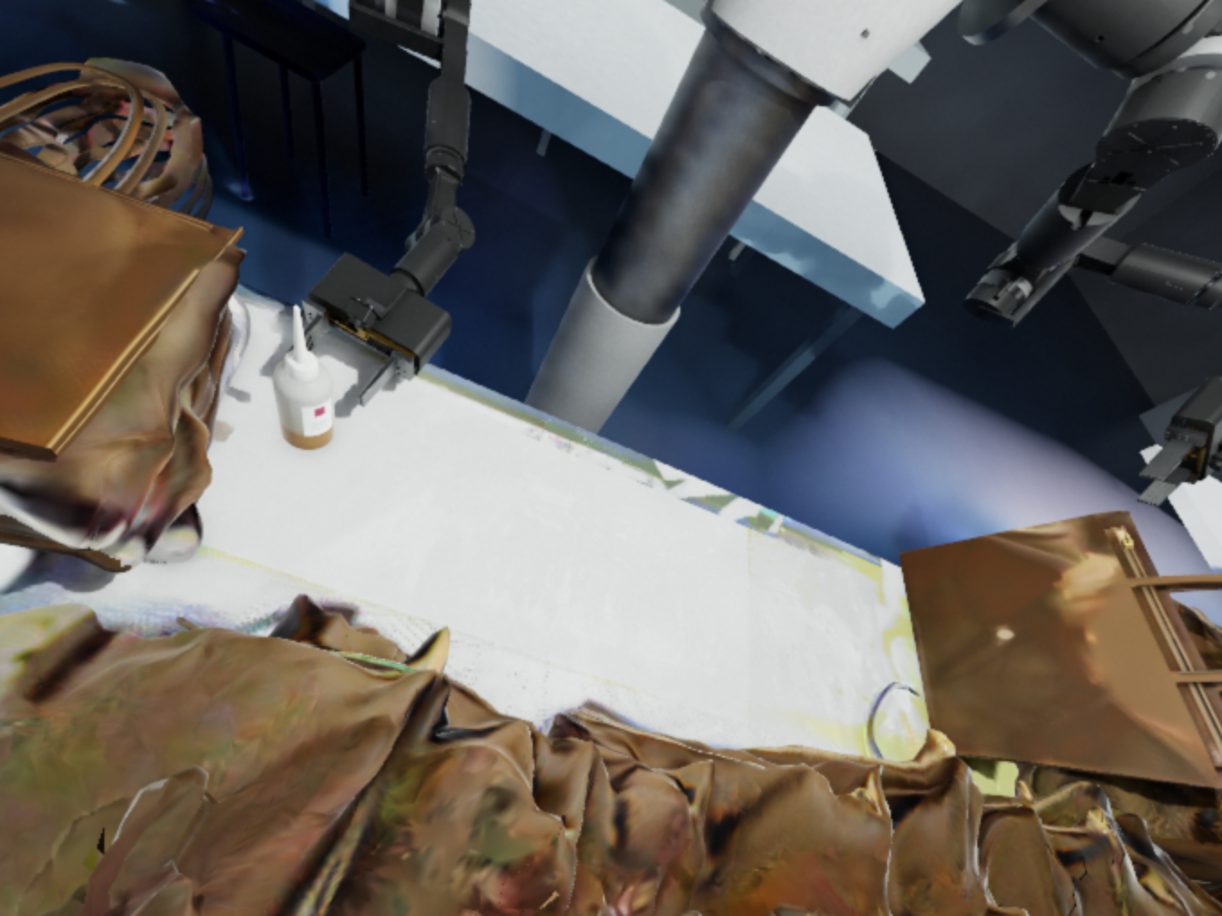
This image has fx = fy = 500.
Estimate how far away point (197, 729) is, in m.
0.346
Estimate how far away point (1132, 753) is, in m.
0.590
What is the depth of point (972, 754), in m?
0.679
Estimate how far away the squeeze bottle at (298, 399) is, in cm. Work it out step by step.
Physical size ≈ 5.5 cm
Edges: (275, 401), (332, 397)
Size in the image = √((332 − 275)² + (401 − 397)²) = 57 px
Depth = focal length × physical size ÷ size in the image = 500 × 5.5 ÷ 57 = 48.2 cm
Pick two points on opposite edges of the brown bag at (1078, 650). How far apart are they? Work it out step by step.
Physical size ≈ 37.0 cm
Edges: (1078, 516), (1078, 772)
Size in the image = 772 − 516 = 256 px
